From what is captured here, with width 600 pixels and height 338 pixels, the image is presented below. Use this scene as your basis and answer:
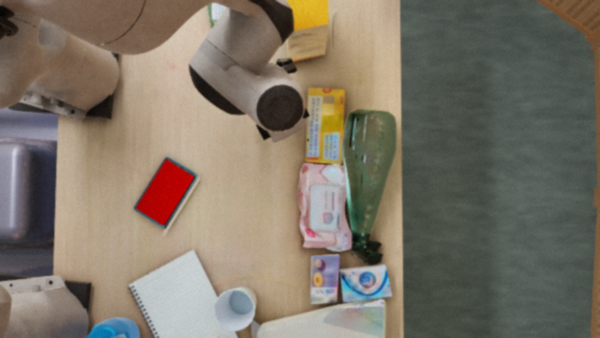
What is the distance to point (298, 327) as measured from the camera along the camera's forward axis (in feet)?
3.73

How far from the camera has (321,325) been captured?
113.6cm

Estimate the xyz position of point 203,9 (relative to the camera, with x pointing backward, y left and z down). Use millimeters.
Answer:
(-1263, 198, -327)

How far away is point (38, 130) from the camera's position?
164.7 centimetres

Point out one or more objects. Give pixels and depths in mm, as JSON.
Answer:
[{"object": "yellow box", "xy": [327, 140], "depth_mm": 1211}, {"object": "pink wet wipes pack", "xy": [316, 196], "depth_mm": 1186}, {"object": "light blue cup", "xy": [230, 316], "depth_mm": 1168}, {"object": "purple box", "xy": [320, 278], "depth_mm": 1171}, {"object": "green bottle", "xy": [363, 135], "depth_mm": 1131}]

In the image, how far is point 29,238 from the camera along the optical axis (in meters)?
1.28

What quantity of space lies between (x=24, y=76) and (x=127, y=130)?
35.7 centimetres

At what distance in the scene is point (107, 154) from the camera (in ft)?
4.09

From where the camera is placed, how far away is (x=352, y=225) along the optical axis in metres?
1.18

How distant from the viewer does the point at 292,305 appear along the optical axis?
47.73 inches

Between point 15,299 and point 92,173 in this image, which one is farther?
point 92,173

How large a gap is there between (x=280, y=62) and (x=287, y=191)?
0.26 m

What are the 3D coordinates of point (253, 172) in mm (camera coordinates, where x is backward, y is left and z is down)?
(-1235, 93, 7)

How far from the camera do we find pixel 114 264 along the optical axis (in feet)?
4.03

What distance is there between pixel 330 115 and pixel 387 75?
0.476ft

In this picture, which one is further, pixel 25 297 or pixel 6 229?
pixel 6 229

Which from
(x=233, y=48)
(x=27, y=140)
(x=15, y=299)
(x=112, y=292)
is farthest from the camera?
(x=27, y=140)

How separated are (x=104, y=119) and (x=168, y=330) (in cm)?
44.1
